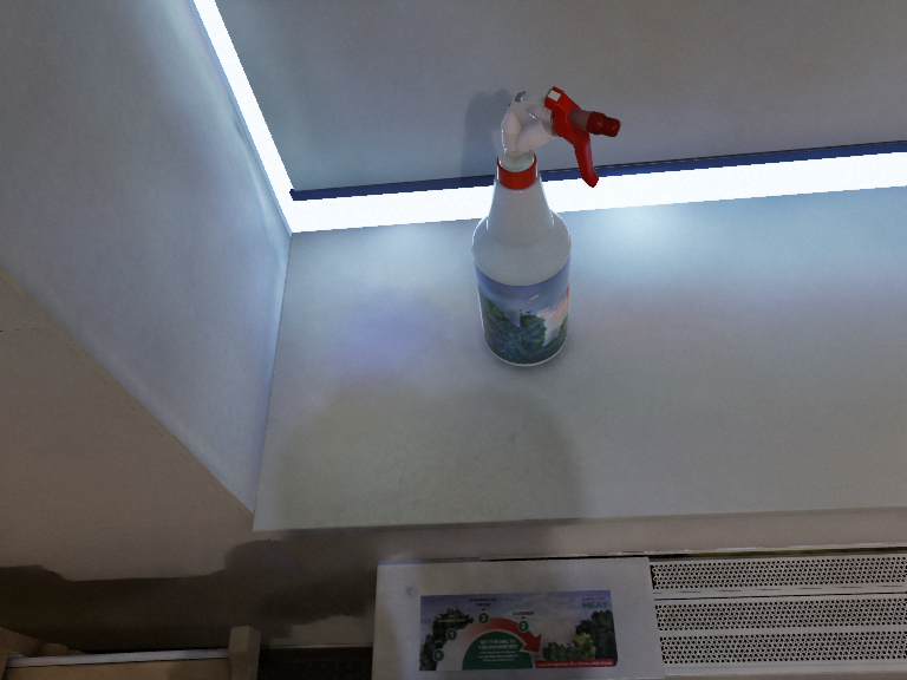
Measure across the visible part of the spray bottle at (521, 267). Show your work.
Physical span ≈ 8.3 cm
Opposite edges: (474, 270), (570, 265)
Span in pixels = √((570 − 474)² + (270 − 265)²) = 96 px
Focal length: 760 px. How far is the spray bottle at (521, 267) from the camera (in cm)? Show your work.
Depth = focal length × physical span ÷ span in pixels = 760 × 8.3 ÷ 96 = 65.7 cm
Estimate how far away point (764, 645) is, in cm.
76.7
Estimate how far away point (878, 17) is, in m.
0.680
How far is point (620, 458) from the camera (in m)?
0.706
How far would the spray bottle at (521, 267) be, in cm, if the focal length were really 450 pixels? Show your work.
Depth = focal length × physical span ÷ span in pixels = 450 × 8.3 ÷ 96 = 38.9 cm
